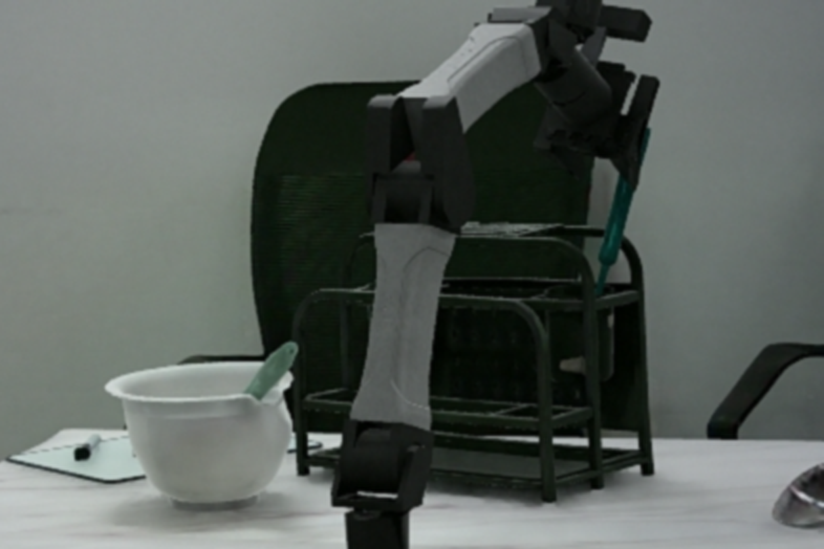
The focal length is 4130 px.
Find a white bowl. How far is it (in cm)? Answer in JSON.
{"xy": [226, 454], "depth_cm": 428.8}
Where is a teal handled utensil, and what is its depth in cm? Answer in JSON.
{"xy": [608, 247], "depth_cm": 437.0}
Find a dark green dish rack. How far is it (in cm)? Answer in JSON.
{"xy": [616, 398], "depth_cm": 442.2}
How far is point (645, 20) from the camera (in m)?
4.274
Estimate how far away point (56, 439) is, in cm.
483.2
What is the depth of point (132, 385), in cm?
440.5
